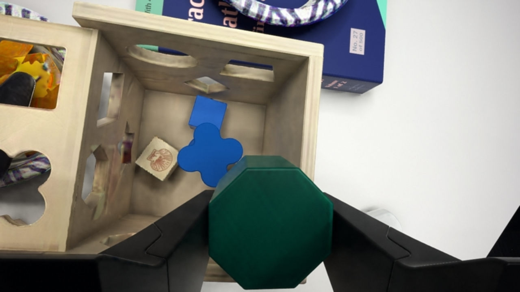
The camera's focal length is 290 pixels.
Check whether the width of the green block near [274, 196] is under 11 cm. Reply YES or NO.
YES
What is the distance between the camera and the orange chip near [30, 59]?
~25.1 cm
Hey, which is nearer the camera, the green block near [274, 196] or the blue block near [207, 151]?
the green block
